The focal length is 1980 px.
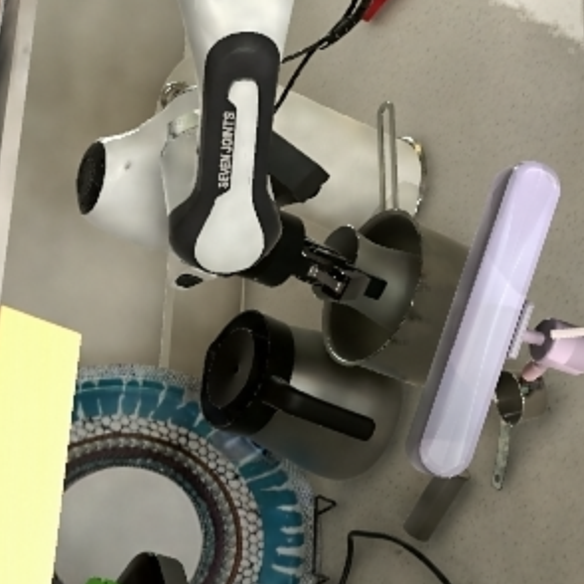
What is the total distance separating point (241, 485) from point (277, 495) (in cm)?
4.1

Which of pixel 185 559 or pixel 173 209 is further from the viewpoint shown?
pixel 185 559

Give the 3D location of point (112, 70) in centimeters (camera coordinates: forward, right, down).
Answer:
(257.5, -23.4, -28.9)

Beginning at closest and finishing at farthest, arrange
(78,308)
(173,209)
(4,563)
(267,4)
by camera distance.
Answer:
1. (4,563)
2. (267,4)
3. (173,209)
4. (78,308)

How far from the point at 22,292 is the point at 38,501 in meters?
1.62

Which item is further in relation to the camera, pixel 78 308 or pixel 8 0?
pixel 78 308

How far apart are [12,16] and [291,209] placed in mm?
396

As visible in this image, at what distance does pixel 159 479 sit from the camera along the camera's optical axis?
219.3cm

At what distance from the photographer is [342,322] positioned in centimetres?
212.0

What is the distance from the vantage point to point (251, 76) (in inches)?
63.07

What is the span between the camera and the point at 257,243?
1722 millimetres

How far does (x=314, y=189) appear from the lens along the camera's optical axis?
185.4 centimetres

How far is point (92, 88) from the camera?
2.54 metres

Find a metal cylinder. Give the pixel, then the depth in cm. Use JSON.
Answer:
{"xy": [438, 503], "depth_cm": 197.1}

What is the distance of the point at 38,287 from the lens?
2.35m

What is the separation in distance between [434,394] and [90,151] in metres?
0.83

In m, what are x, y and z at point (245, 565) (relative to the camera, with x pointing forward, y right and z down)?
(2.150, -0.051, 0.297)

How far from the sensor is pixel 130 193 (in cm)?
178.7
